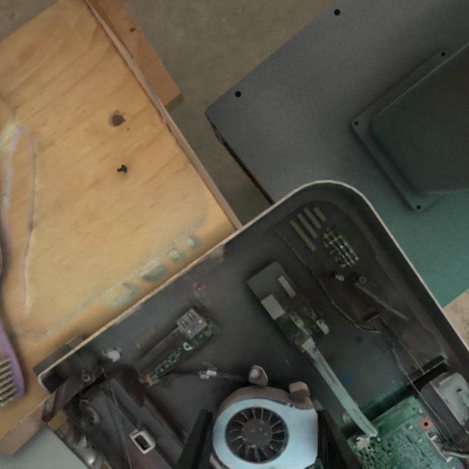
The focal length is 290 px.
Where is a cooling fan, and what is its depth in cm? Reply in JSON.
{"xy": [289, 430], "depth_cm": 15.7}
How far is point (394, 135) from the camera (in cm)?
41.5
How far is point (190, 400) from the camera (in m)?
0.179
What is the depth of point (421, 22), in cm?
46.1
